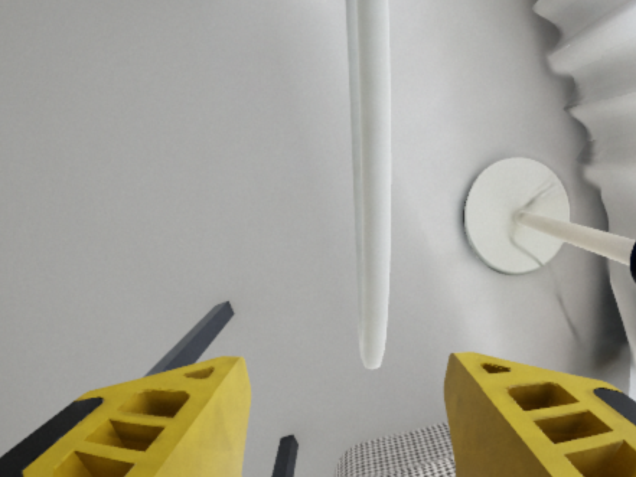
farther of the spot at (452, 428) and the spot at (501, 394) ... spot at (452, 428)
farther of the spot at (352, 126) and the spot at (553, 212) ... spot at (553, 212)
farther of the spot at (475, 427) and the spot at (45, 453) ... spot at (475, 427)
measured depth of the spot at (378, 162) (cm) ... 8.6
